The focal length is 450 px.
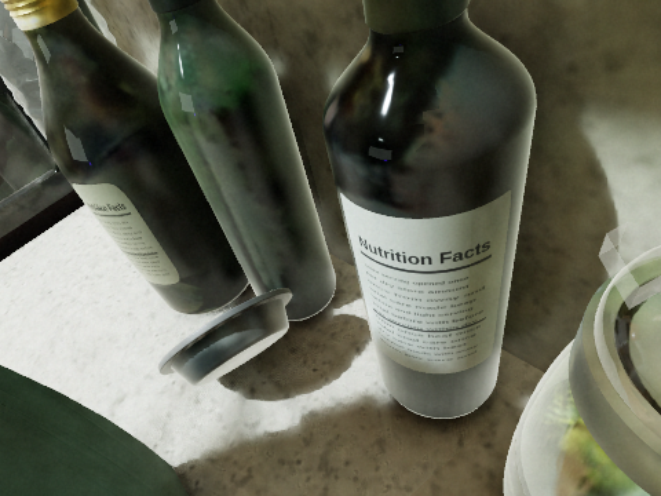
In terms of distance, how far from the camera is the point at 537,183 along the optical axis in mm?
200

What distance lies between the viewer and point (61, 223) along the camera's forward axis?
508mm

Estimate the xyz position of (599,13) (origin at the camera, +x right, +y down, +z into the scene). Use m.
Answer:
(0.082, -0.072, 0.145)

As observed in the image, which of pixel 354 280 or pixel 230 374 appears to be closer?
pixel 230 374

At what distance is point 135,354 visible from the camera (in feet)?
1.160

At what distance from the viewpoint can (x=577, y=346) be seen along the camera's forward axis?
0.137 meters

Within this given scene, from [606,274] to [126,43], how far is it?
423mm

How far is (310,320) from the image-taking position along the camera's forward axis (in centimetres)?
34.5

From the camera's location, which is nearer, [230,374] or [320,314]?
[230,374]

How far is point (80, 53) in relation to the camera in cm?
23.5

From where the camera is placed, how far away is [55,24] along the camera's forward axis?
0.738 ft

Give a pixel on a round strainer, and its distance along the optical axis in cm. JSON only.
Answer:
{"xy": [240, 342], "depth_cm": 25.3}

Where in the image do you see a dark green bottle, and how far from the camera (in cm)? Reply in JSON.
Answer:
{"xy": [270, 240], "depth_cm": 28.0}

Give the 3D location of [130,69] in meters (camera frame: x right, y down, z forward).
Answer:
(-0.119, -0.106, 0.255)

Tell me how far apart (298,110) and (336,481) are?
228mm

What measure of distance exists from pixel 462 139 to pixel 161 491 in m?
0.222

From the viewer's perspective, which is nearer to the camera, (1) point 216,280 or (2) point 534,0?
(2) point 534,0

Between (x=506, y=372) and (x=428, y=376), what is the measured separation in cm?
8.0

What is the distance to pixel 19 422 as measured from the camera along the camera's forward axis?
0.153 meters
